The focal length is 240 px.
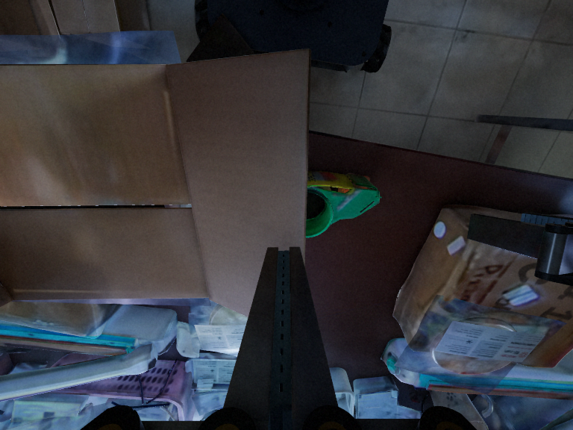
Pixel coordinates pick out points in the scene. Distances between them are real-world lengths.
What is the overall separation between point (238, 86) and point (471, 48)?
1226 millimetres

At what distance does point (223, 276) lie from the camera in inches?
7.03

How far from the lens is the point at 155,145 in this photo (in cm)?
15.0

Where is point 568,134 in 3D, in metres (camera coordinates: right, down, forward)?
(1.238, -0.353, 1.052)

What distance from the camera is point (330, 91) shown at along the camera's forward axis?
3.190ft

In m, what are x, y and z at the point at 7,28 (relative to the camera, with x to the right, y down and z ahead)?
(-0.762, -0.508, 0.653)

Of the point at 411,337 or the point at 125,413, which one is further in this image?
the point at 411,337

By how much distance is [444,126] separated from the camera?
1033 millimetres

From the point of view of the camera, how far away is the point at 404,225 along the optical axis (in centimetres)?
40.1

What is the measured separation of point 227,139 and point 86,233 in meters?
0.14

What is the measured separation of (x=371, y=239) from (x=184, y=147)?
0.35 metres

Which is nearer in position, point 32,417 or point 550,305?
point 550,305

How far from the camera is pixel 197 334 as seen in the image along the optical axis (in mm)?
463

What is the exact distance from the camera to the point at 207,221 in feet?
0.54

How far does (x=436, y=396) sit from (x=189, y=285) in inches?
25.99

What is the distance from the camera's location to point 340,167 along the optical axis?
1.175 feet

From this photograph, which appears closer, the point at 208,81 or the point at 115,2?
the point at 208,81
